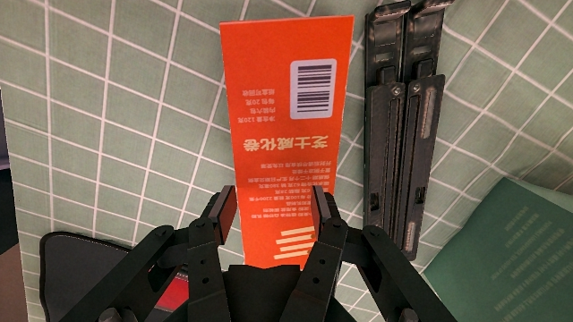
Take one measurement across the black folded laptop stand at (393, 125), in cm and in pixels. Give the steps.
True size ≈ 6.5 cm
Opposite edges: (363, 121), (436, 131)
Apparent size = √((436 - 363)² + (131 - 121)²) = 74 px
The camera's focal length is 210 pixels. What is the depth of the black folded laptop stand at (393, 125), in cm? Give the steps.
Depth = focal length · true size / apparent size = 210 · 6.5 / 74 = 18.4 cm
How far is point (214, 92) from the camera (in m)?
0.193
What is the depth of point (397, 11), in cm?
15.1
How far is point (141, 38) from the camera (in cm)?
17.5
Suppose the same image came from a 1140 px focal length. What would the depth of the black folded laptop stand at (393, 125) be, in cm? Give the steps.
Depth = focal length · true size / apparent size = 1140 · 6.5 / 74 = 100.1 cm
